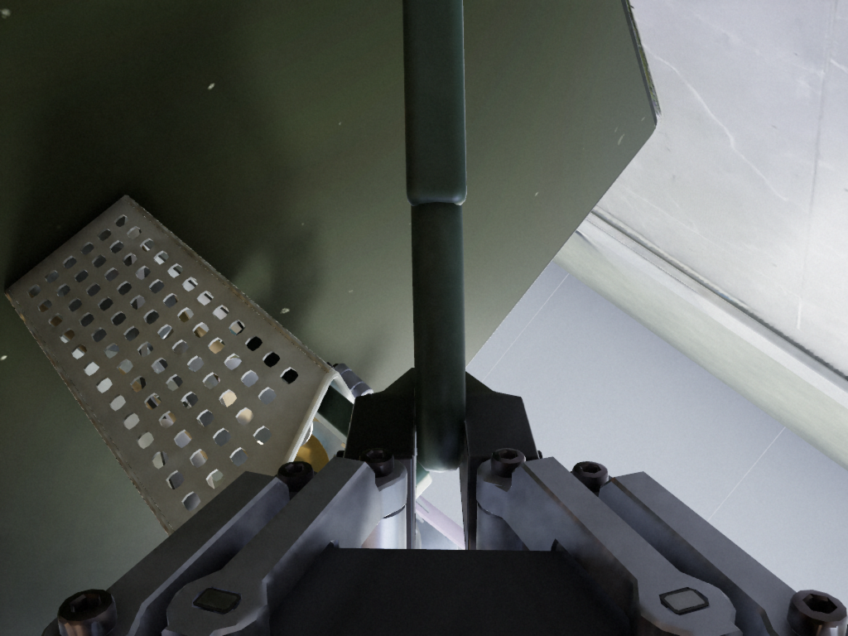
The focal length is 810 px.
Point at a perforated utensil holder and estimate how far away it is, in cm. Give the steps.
Location: (294, 410)
Edge pixels: (91, 421), (248, 296)
Apparent span = √((248 - 91)² + (421 - 296)²) = 201 px
Physical span ≈ 6.9 cm
Distance = focal length · physical span / apparent span = 810 · 6.9 / 201 = 27.8 cm
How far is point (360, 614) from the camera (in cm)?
9.8
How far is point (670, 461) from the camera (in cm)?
179.6
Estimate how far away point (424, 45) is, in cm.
14.6
